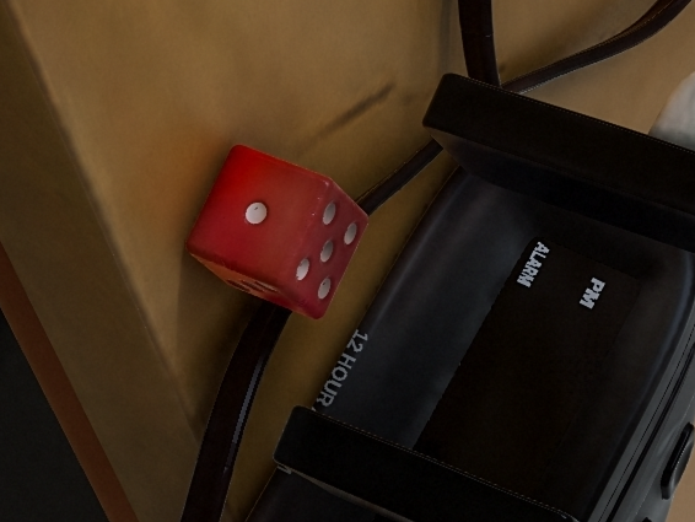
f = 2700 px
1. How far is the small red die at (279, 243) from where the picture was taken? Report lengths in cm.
I'd say 32.9 centimetres.
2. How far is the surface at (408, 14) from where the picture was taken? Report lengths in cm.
I'd say 36.5 centimetres.
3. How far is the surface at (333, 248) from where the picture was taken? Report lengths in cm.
I'd say 33.6 centimetres.
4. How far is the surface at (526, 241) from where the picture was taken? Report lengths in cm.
I'd say 38.5 centimetres.
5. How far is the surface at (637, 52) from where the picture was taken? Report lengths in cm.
I'd say 44.0 centimetres.
